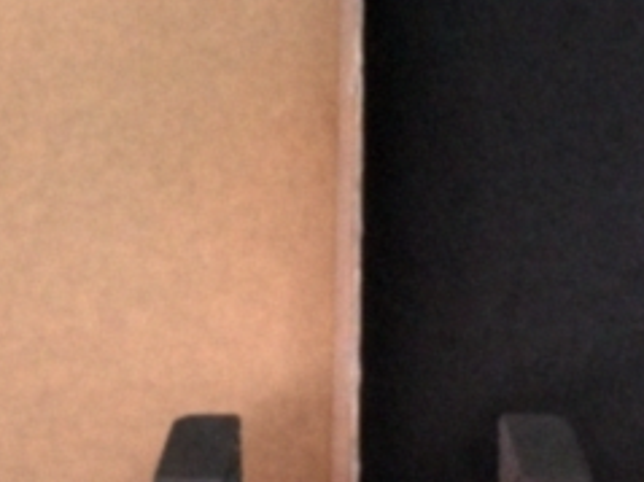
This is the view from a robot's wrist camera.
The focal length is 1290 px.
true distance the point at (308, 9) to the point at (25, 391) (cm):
8
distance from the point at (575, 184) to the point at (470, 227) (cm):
2
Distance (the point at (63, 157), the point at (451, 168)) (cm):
7
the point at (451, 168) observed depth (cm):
22
